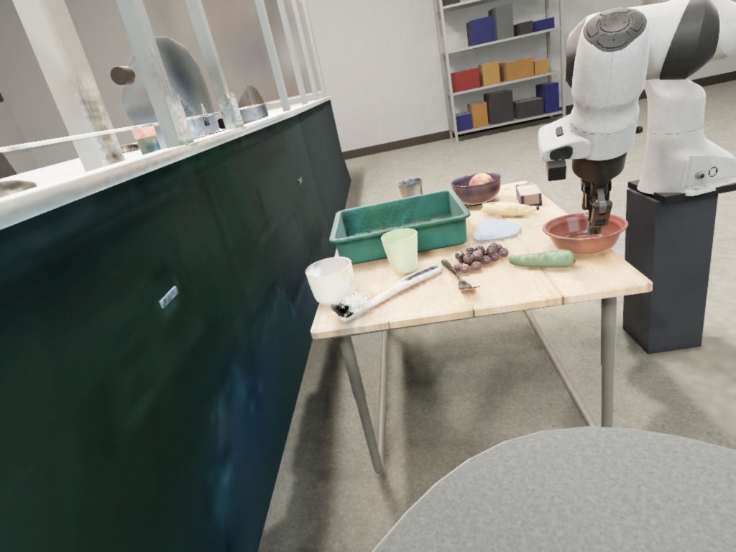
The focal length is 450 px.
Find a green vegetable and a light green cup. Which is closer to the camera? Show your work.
Green vegetable: pixel (559, 256), depth ≈ 84.3 cm
Light green cup: pixel (404, 255), depth ≈ 95.1 cm
Depths: 84.3 < 95.1
Closer to the camera: green vegetable
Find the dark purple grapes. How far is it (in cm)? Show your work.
Pixel: (469, 257)
Edge pixels: (455, 263), (508, 251)
Size in the image = √((508 − 455)² + (263 − 251)²) = 54 px
True size ≈ 11.7 cm
Depth = focal length × true size / size in the image = 450 × 11.7 / 54 = 97.5 cm
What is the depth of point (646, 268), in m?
1.169
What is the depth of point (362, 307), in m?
0.829
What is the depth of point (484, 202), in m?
1.307
